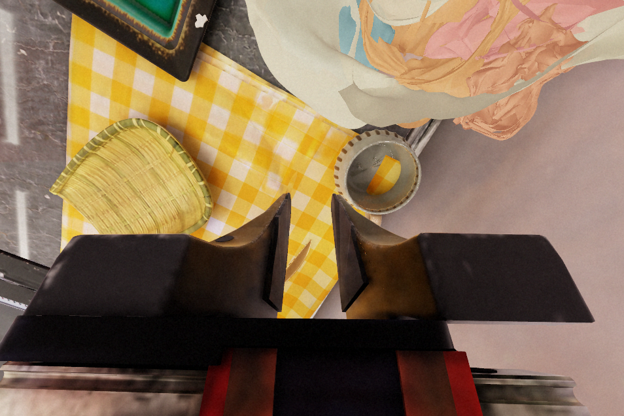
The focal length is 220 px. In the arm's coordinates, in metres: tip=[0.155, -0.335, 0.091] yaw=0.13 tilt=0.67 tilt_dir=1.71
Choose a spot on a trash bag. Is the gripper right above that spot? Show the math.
Trash bag: pixel (617, 32)
Where the gripper would land: (314, 154)
Offset right in the image ≈ 0.166 m
Offset up in the image ≈ 0.084 m
Image right, in the arm's axes = (cos(yaw), sin(yaw)) = (cos(0.13), sin(0.13)) = (0.992, 0.130)
Image up, in the arm's axes = (-sin(yaw), cos(yaw)) = (-0.130, 0.992)
Move = offset right × image right + offset up × image up = 0.166 × (0.992, 0.130) + 0.084 × (-0.130, 0.992) = (0.154, 0.105) m
Goal = tip + move = (0.155, -0.335) + (0.154, 0.105) = (0.309, -0.230) m
Length of the move = √(0.154² + 0.105²) = 0.186 m
Lined up (within 0.02 m)? 0.186 ≥ 0.02, so no
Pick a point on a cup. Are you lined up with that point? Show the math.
Cup: pixel (373, 148)
Where the gripper would land: (314, 154)
Offset right in the image ≈ 0.081 m
Offset up in the image ≈ 0.008 m
Image right, in the arm's axes = (cos(yaw), sin(yaw)) = (cos(0.13), sin(0.13)) = (0.992, 0.130)
Image up, in the arm's axes = (-sin(yaw), cos(yaw)) = (-0.130, 0.992)
Move = offset right × image right + offset up × image up = 0.081 × (0.992, 0.130) + 0.008 × (-0.130, 0.992) = (0.079, 0.018) m
Goal = tip + move = (0.155, -0.335) + (0.079, 0.018) = (0.234, -0.317) m
Length of the move = √(0.079² + 0.018²) = 0.081 m
Lined up (within 0.02 m)? 0.081 ≥ 0.02, so no
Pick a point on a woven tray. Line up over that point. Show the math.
Woven tray: pixel (154, 188)
Where the gripper would land: (314, 154)
Offset right in the image ≈ -0.244 m
Offset up in the image ≈ -0.047 m
Image right, in the arm's axes = (cos(yaw), sin(yaw)) = (cos(0.13), sin(0.13)) = (0.992, 0.130)
Image up, in the arm's axes = (-sin(yaw), cos(yaw)) = (-0.130, 0.992)
Move = offset right × image right + offset up × image up = -0.244 × (0.992, 0.130) + (-0.047) × (-0.130, 0.992) = (-0.236, -0.078) m
Goal = tip + move = (0.155, -0.335) + (-0.236, -0.078) = (-0.081, -0.413) m
Length of the move = √((-0.236)² + (-0.078)²) = 0.249 m
Already lined up (within 0.02 m)? 0.249 ≥ 0.02, so no
